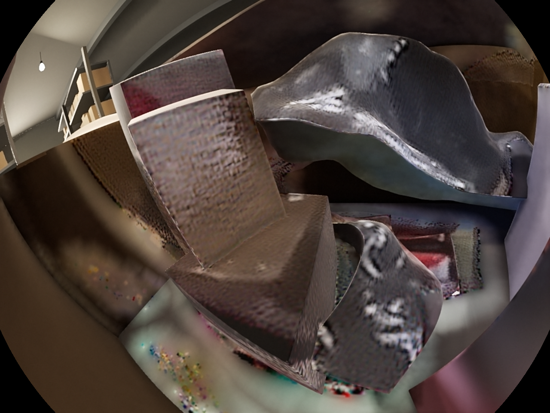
<question>How far from the camera would you say the narrow brown box at column 206, row 183 is?</question>
<answer>It's 140 millimetres away.</answer>
<question>Which of the dark plastic bag at column 401, row 107 and the small brown box at column 289, row 295 is the camera farther from?</question>
<answer>The dark plastic bag is more distant.</answer>
<question>Which is farther out, pixel column 242, row 92 or pixel column 447, row 198?</question>
<answer>My answer is pixel column 447, row 198.</answer>
<question>How far away does pixel column 240, row 78 sit from the point where this was shot?</question>
<answer>Roughly 297 millimetres.</answer>
<question>In this picture, how far from the camera is pixel column 329, row 332?</question>
<answer>Pixel column 329, row 332 sits about 116 millimetres away.</answer>
